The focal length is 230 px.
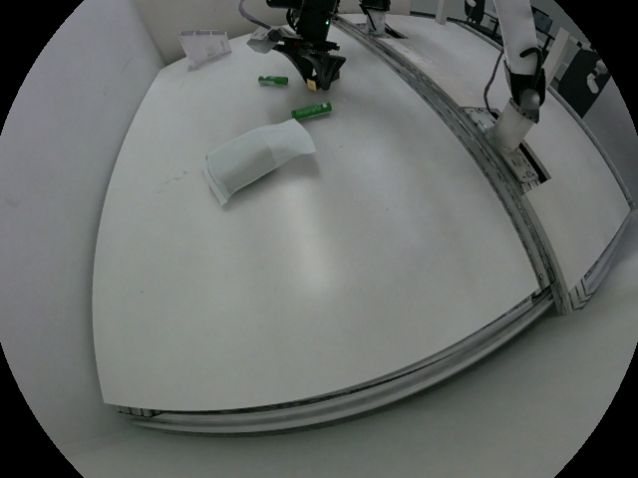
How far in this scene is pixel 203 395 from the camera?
208 mm

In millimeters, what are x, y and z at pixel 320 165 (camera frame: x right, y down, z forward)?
(2, -104, 318)

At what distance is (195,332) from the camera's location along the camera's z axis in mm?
239

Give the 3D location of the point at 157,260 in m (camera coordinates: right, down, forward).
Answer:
(-0.237, 0.031, 0.279)

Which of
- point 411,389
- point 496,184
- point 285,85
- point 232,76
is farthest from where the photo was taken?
point 232,76

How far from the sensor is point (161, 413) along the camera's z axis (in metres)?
0.22

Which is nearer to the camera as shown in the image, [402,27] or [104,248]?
[104,248]

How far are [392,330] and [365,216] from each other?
0.14 metres

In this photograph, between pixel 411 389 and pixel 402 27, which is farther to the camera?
pixel 402 27

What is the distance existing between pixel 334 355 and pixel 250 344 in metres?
0.09

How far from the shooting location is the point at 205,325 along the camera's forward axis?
0.795 ft

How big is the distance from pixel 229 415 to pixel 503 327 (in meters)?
0.41

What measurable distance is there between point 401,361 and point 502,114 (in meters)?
0.44

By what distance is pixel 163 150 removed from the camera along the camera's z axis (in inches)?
14.63

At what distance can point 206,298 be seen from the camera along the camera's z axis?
25.5 cm

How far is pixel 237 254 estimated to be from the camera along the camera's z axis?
27.5 cm

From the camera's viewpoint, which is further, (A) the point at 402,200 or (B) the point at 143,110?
(B) the point at 143,110

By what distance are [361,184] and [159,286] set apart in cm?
31.3

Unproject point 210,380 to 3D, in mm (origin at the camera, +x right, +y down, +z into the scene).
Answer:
(-127, 167, 216)

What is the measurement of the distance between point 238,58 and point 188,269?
638 millimetres

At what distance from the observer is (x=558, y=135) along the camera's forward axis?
339mm

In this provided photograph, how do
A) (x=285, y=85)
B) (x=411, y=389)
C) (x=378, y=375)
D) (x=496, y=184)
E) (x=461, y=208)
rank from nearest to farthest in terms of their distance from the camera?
1. (x=378, y=375)
2. (x=411, y=389)
3. (x=461, y=208)
4. (x=496, y=184)
5. (x=285, y=85)

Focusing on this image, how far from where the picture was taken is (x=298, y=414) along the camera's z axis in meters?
0.24
